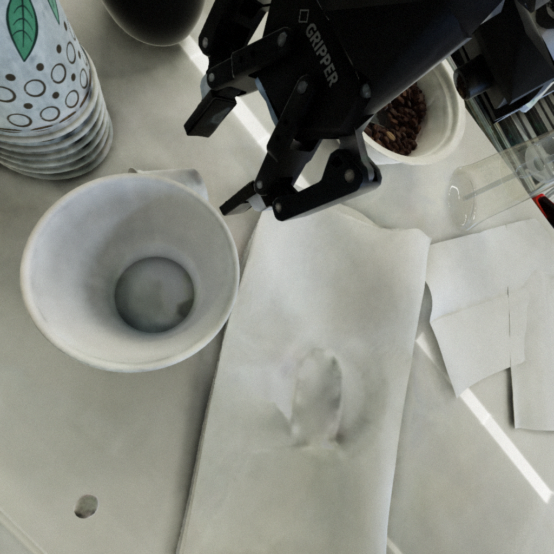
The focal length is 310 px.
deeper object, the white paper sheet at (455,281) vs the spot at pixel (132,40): The white paper sheet at (455,281)
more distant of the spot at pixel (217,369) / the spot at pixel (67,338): The spot at pixel (217,369)
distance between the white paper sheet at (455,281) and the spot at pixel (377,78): 26.8 centimetres
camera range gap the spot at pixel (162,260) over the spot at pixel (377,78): 11.0 centimetres
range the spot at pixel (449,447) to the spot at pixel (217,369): 24.7 centimetres
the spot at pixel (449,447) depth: 30.9 centimetres
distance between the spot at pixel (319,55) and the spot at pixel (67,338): 17.3 centimetres
